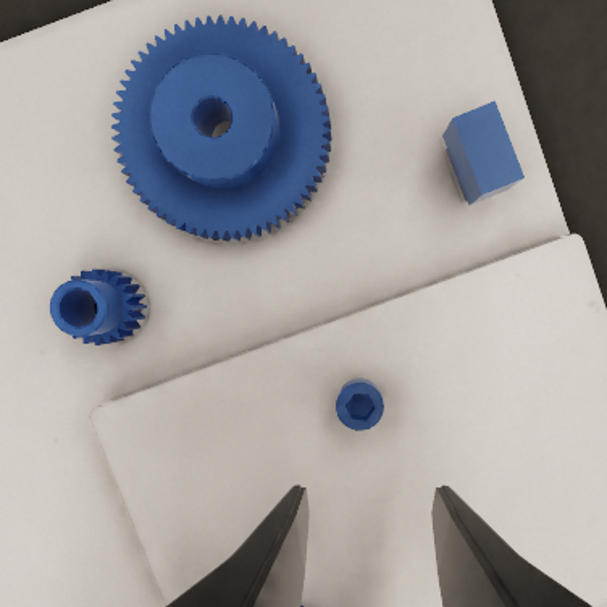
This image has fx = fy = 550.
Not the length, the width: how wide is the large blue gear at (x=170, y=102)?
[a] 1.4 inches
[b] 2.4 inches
b
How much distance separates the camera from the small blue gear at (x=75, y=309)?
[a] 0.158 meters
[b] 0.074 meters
a
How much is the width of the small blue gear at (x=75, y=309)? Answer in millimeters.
26 millimeters.
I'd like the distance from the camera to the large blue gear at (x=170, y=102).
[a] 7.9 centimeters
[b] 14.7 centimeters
b
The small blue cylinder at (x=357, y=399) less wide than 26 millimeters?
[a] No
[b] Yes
b
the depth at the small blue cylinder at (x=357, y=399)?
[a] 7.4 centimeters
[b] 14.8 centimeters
b
